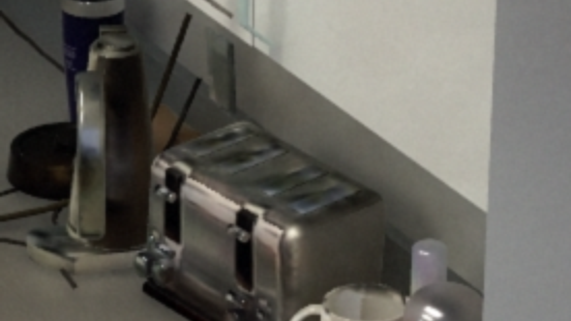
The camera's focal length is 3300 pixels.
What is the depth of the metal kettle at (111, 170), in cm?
378.2
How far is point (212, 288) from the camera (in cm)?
364.8
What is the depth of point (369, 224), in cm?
358.6
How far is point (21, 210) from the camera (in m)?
3.942
